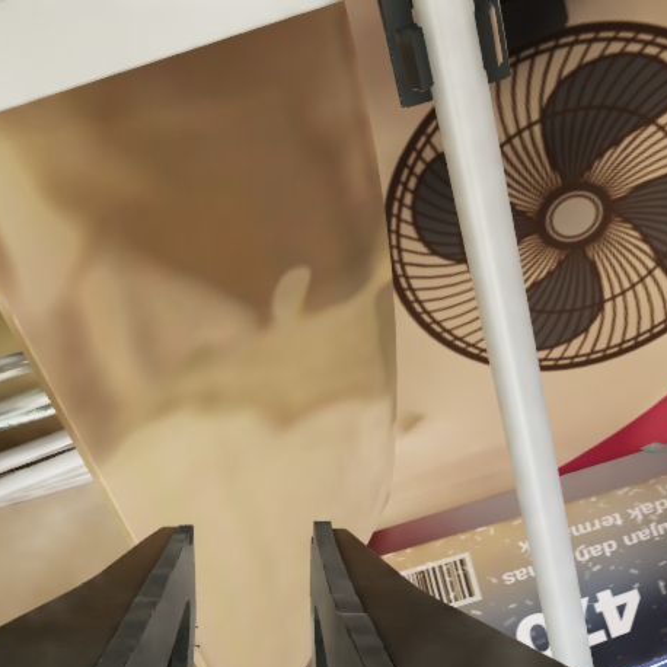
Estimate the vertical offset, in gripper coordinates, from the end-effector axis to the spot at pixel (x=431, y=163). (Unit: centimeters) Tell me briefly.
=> It's 2 centimeters up.
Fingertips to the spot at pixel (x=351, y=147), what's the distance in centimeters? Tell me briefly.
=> I estimate 12 centimeters.
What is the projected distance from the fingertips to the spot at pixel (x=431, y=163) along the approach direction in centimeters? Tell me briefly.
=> Roughly 19 centimeters.
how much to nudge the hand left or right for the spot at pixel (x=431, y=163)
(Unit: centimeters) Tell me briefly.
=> Roughly 6 centimeters right for the spot at pixel (x=431, y=163).
